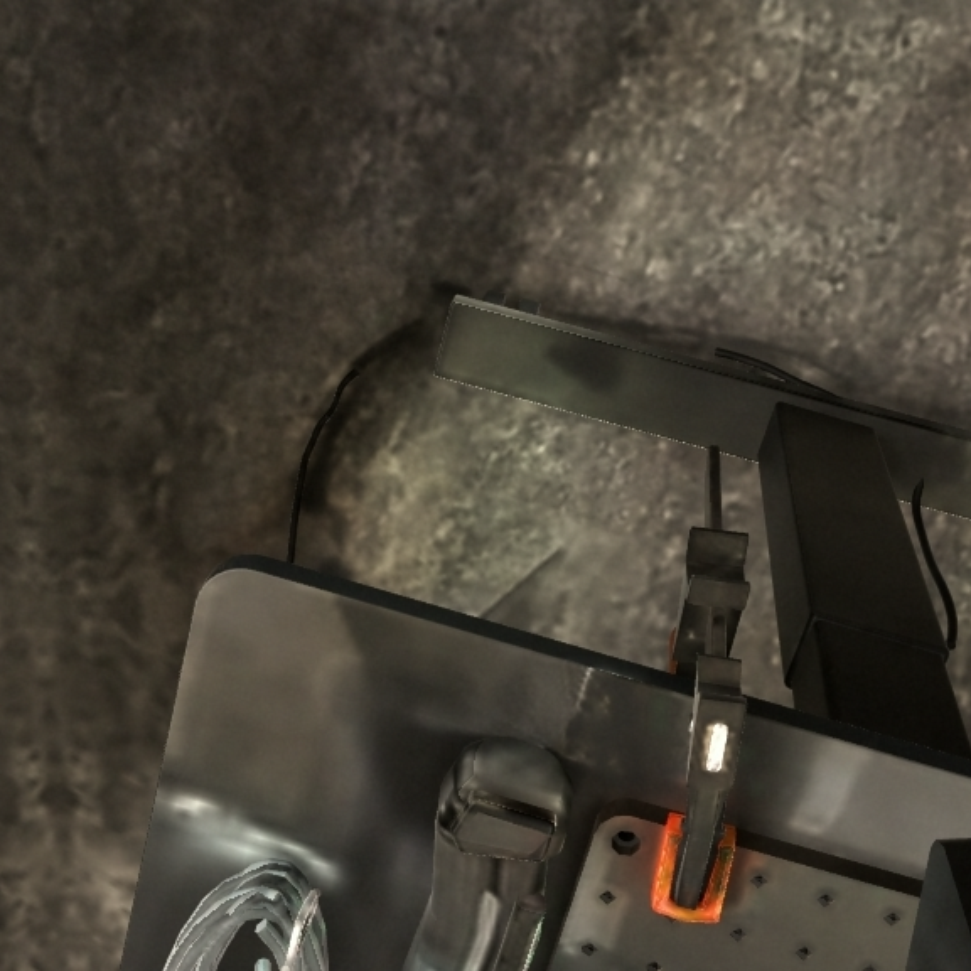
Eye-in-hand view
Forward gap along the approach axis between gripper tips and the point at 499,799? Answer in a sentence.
That'd be 11.3 in.
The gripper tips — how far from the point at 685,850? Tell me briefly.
16.0 in from the fingertips.
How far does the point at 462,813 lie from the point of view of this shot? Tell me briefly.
21.2 in from the camera.
